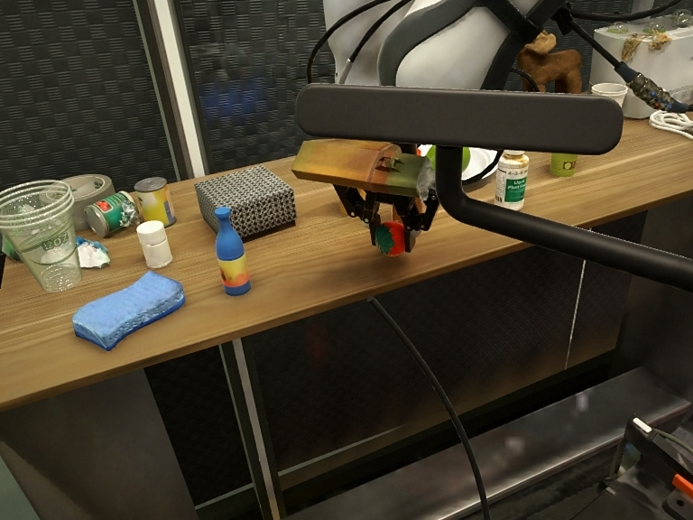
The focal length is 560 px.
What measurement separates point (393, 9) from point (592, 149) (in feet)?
0.77

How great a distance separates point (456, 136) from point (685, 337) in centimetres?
142.8

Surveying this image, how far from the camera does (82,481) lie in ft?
2.36

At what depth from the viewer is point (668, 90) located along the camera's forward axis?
1.06 meters

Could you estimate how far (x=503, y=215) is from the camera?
32.2 cm

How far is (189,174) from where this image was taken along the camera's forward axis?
1.01 m

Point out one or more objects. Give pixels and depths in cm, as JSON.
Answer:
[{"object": "clear plastic cups", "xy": [32, 199], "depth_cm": 70.4}, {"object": "patterned box", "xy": [256, 191], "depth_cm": 78.3}, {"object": "red toy", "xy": [391, 229], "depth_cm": 68.9}, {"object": "white jar", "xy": [157, 253], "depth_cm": 73.2}]

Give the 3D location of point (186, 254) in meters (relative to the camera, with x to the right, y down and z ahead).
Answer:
(-0.220, -0.008, 0.770)

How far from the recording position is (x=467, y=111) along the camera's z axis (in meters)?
0.30

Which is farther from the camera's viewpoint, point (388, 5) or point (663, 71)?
point (663, 71)

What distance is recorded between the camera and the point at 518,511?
1562 mm

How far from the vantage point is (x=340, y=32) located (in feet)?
1.65

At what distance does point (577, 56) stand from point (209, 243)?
30.69 inches

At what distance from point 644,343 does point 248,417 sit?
1137 mm

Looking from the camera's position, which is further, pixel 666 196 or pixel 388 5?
pixel 666 196

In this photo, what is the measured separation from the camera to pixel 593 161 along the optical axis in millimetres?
937

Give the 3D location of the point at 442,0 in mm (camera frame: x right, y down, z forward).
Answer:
(68, -185, 400)

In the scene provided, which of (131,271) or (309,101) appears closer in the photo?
(309,101)
